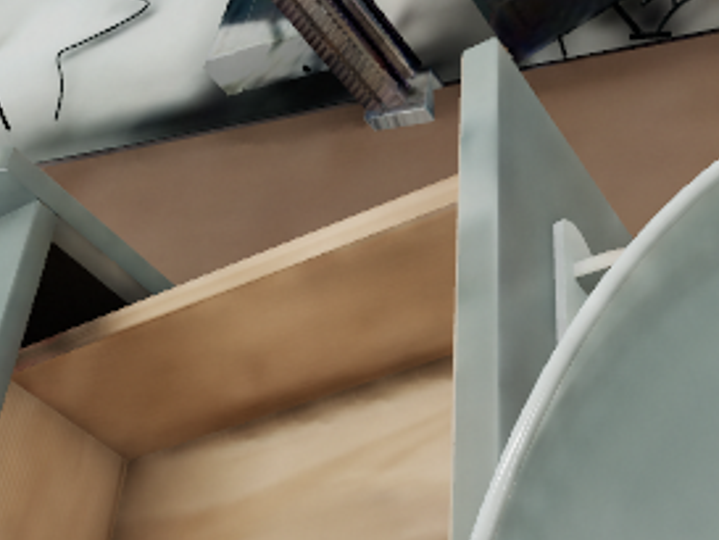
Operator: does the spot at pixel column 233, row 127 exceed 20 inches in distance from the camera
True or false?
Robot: True.
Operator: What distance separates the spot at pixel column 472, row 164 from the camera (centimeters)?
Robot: It's 42 centimeters away.
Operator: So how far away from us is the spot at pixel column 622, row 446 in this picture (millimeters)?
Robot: It's roughly 145 millimeters from the lens.
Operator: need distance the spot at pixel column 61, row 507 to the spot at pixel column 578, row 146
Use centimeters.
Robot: The distance is about 45 centimeters.
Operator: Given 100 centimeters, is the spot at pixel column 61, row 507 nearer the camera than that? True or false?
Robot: True.
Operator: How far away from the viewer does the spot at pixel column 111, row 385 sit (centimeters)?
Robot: Maybe 61 centimeters.
